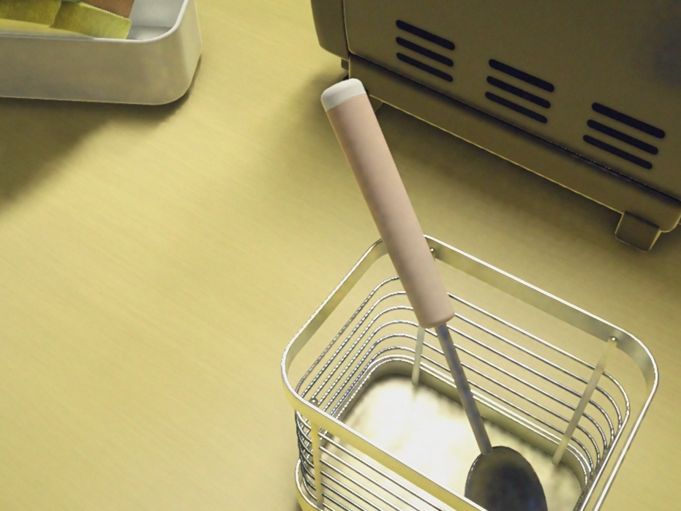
- distance camera the silver wire basket at (423, 457)
- The silver wire basket at (423, 457) has a depth from the camera of 0.313 m.
- distance camera the long-handled utensil at (367, 154)
- The long-handled utensil at (367, 154) has a depth from the camera of 0.251 m.
- distance camera the point at (77, 207)
- The point at (77, 207) has a depth from the camera of 0.416 m.
- distance camera the point at (324, 368)
- The point at (324, 368) has a depth from the camera of 0.269 m.
- distance camera the point at (269, 372)
- The point at (269, 372) has a depth from the camera of 0.350 m.
- distance camera the point at (156, 113)
- The point at (156, 113) has a depth from the camera of 0.464 m.
- The point at (493, 486) and the point at (47, 197): which is further from the camera?
- Measured from the camera, the farther of the point at (493, 486) and the point at (47, 197) is the point at (47, 197).
- distance from camera to the point at (555, 322)?
- The distance from the camera to the point at (555, 322) is 0.366 m.
